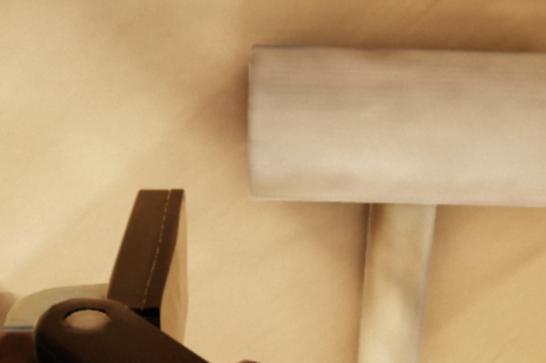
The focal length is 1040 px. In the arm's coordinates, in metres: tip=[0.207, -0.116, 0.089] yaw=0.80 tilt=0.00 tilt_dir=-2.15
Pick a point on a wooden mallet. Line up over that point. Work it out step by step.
Wooden mallet: at (397, 109)
Spot straight below the gripper: (425, 165)
Gap right in the image ≈ -0.006 m
Gap up in the image ≈ 0.010 m
Image right, in the arm's axes = (cos(yaw), sin(yaw)) = (cos(0.80), sin(0.80)) = (0.697, 0.717)
Image up, in the arm's axes = (-sin(yaw), cos(yaw)) = (-0.717, 0.697)
Move = gap right × image right + gap up × image up = -0.006 × (0.697, 0.717) + 0.010 × (-0.717, 0.697) = (-0.011, 0.003) m
Goal = tip + move = (0.207, -0.116) + (-0.011, 0.003) = (0.196, -0.113) m
Distance to move = √((-0.011)² + 0.003²) = 0.011 m
Lined up already (within 0.02 m)? 0.011 < 0.02, so yes
